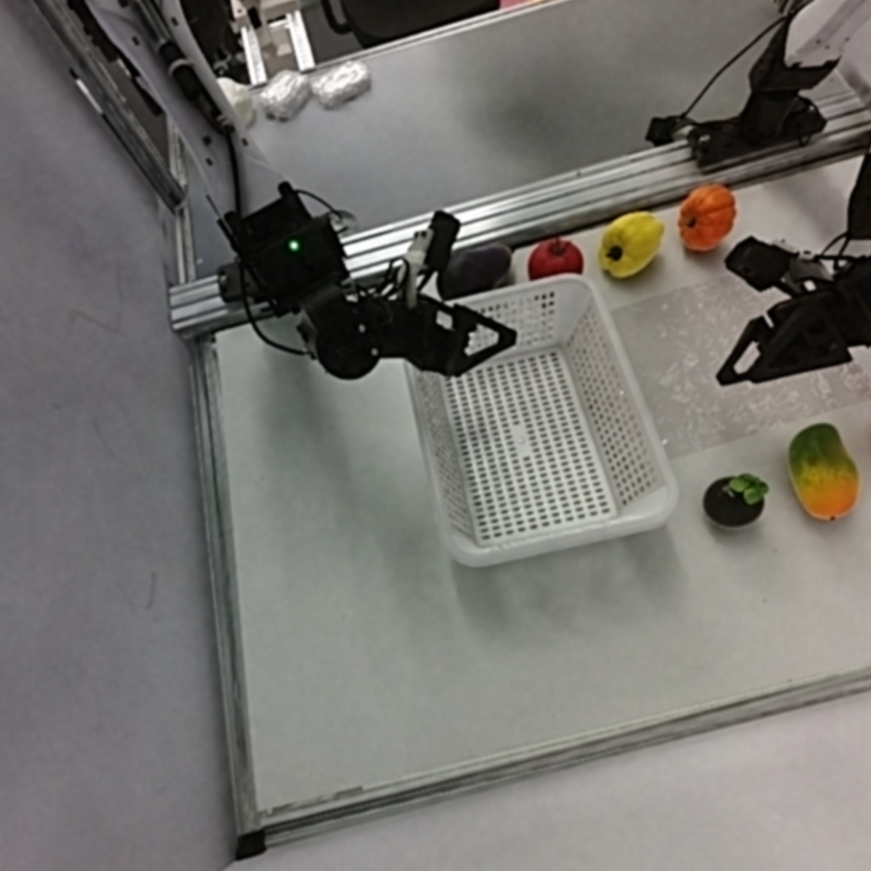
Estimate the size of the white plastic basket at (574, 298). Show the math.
Actual span ≈ 26.4 cm
Opposite edges: (420, 443), (641, 393)
Span in pixels = sqrt((641 - 420)^2 + (443 - 393)^2) = 227 px
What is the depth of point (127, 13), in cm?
35.0
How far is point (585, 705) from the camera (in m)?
0.55
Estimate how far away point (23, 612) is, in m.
0.38
